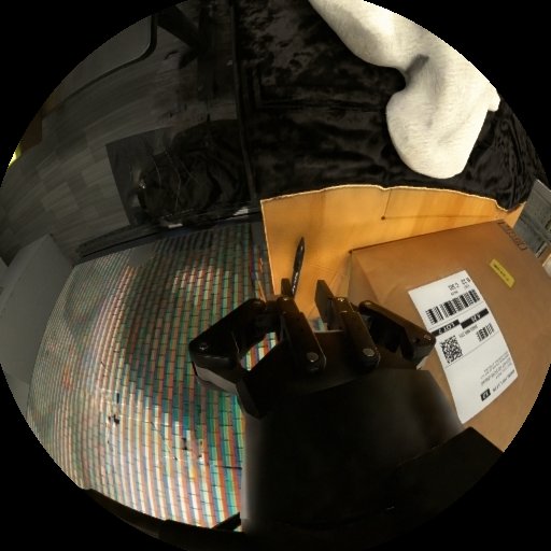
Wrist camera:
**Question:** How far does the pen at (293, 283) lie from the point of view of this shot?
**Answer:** 268 millimeters

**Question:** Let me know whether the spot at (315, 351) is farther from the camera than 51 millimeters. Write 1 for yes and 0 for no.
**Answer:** 1

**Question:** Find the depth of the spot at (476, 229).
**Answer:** 207 millimeters

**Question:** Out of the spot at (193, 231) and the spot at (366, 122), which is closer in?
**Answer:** the spot at (366, 122)

